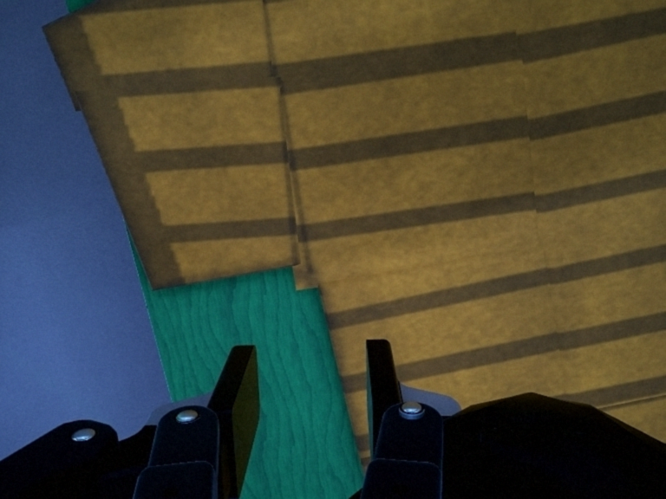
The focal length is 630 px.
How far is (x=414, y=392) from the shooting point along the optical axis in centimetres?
14.0

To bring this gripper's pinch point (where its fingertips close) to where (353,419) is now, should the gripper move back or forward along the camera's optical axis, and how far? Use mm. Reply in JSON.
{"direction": "forward", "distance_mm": 72}

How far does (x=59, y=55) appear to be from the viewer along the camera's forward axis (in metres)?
0.208

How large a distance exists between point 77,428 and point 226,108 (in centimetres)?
12.4

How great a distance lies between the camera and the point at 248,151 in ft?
0.707

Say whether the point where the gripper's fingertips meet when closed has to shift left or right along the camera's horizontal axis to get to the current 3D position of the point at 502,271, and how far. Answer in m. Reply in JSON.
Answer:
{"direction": "right", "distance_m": 0.067}

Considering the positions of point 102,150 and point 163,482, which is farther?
point 102,150

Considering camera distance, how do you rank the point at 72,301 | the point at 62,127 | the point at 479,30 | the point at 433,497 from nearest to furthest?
1. the point at 433,497
2. the point at 479,30
3. the point at 62,127
4. the point at 72,301

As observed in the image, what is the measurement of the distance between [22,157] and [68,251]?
0.162ft

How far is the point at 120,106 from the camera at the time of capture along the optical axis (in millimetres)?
212

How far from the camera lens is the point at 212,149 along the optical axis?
215 millimetres

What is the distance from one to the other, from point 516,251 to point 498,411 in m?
0.125

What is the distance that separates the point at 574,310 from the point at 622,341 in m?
0.023

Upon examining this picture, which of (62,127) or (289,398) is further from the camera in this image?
(62,127)

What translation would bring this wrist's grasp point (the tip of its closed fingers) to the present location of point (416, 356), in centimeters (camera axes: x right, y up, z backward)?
(3.7, -0.6, -6.6)

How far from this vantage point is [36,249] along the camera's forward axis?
30.7 cm

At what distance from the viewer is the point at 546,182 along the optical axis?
21.8 centimetres

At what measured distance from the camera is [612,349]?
23.4 cm

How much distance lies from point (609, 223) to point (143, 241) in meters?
0.166

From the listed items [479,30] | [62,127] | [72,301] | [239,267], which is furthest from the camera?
[72,301]

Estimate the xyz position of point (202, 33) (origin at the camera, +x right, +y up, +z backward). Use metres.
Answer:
(-0.043, 0.071, -0.206)

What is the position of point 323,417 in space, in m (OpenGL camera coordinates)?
(-0.004, -0.066, -0.246)

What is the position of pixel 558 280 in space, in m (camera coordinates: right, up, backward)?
(0.082, -0.011, -0.227)

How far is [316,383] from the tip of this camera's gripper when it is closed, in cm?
7.6

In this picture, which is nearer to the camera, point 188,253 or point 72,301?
point 188,253

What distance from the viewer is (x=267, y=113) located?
0.212 m

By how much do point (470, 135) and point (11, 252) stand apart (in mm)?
229
